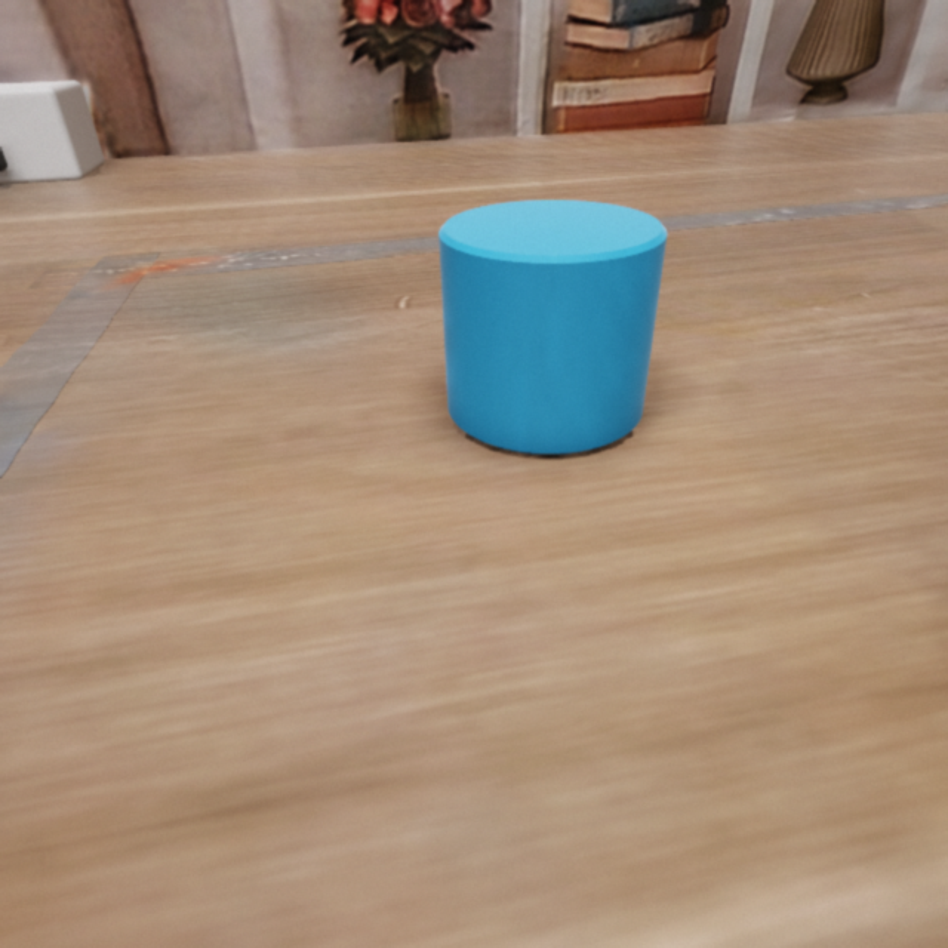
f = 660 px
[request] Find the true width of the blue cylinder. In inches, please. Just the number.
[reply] 1.6
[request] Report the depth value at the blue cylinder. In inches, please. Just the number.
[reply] 4.8
